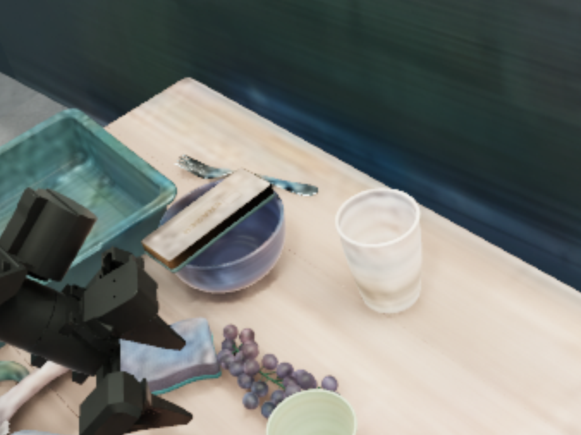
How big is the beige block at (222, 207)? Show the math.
Physical span ≈ 15.2 cm
Opposite edges: (154, 259), (262, 178)
Apparent span = √((262 - 154)² + (259 - 178)²) = 135 px
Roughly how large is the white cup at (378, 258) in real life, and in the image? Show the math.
Physical span ≈ 12.7 cm
Opposite edges: (378, 189), (378, 311)
Apparent span = 311 - 189 = 122 px
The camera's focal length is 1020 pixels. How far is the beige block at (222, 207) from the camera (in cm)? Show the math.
Depth = focal length × physical span / apparent span = 1020 × 15.2 / 135 = 114.8 cm
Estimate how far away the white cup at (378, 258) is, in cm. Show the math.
Depth = focal length × physical span / apparent span = 1020 × 12.7 / 122 = 106.2 cm
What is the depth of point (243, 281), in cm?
108.4
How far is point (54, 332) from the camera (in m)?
0.852
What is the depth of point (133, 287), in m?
0.853
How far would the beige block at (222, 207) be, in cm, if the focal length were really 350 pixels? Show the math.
Depth = focal length × physical span / apparent span = 350 × 15.2 / 135 = 39.4 cm
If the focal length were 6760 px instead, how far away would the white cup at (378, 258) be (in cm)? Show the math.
Depth = focal length × physical span / apparent span = 6760 × 12.7 / 122 = 703.7 cm
